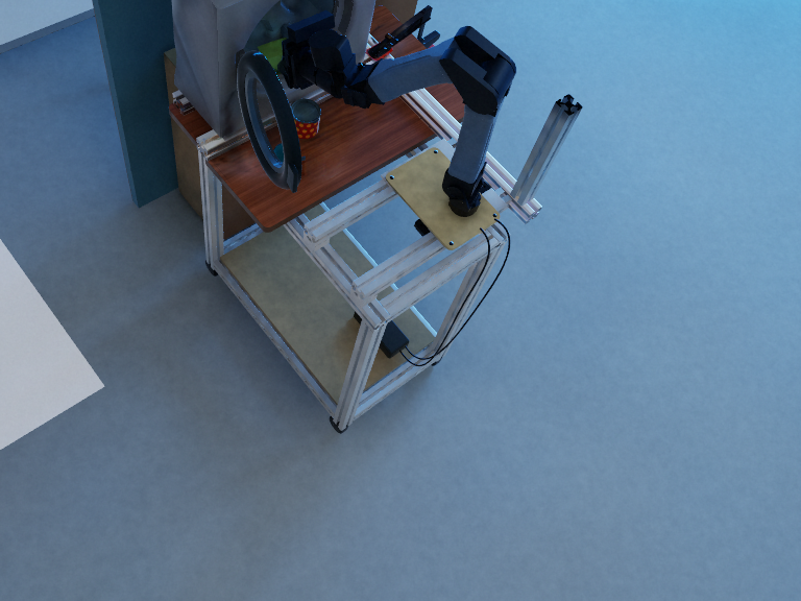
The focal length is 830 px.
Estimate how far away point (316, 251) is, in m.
1.674
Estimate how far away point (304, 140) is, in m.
1.774
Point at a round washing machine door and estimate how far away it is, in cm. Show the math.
Location: (274, 143)
Endpoints: (248, 51), (289, 189)
Span in pixels = √((289 - 248)² + (189 - 51)²) = 144 px
Physical span ≈ 24.8 cm
Depth = focal length × physical span / span in pixels = 830 × 24.8 / 144 = 142.9 cm
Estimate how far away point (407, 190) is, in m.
1.698
